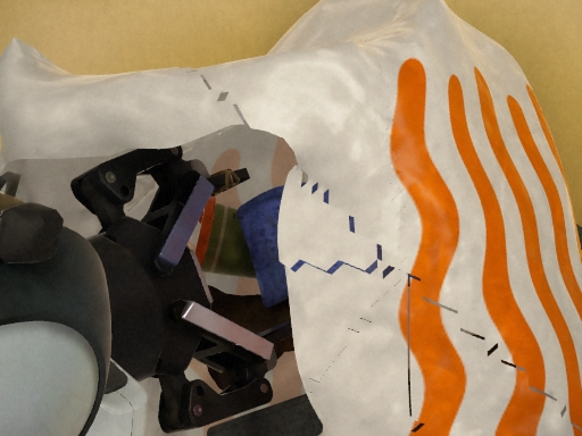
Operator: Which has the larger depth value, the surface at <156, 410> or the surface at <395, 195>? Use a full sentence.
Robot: When the surface at <156, 410> and the surface at <395, 195> are compared by camera distance, the farther is the surface at <156, 410>.
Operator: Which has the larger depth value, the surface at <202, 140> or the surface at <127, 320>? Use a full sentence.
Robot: When the surface at <202, 140> and the surface at <127, 320> are compared by camera distance, the farther is the surface at <202, 140>.
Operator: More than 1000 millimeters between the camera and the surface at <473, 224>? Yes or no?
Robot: no
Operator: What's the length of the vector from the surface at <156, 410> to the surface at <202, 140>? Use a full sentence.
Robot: The segment joining the surface at <156, 410> and the surface at <202, 140> has a length of 167 millimeters.
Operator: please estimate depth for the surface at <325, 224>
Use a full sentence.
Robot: Seen from the camera, the surface at <325, 224> lies at a depth of 444 millimeters.
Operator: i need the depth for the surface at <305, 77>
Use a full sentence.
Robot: Relative to the camera, the surface at <305, 77> sits at a depth of 434 millimeters.
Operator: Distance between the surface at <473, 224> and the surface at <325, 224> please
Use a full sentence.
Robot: The 3D distance between the surface at <473, 224> and the surface at <325, 224> comes to 70 millimeters.
